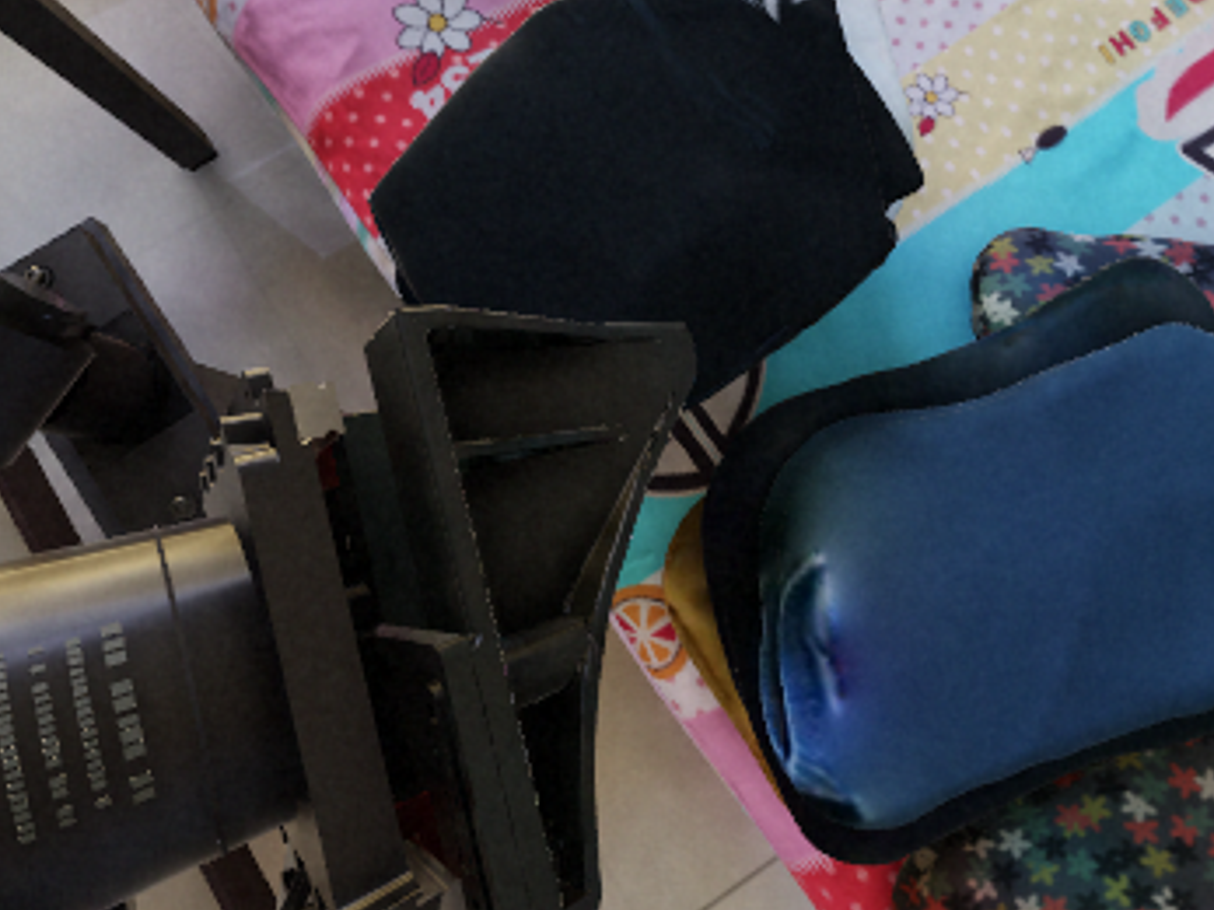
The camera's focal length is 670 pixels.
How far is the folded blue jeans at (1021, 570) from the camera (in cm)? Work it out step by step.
True span ≈ 18.0 cm
Edges: (971, 399), (1075, 751)
Span in pixels = sqrt((1075 - 971)^2 + (751 - 399)^2) = 367 px
Depth = focal length * true span / span in pixels = 670 * 18.0 / 367 = 32.9 cm
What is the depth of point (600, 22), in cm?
30.8
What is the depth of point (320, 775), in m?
0.10
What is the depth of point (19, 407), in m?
0.31
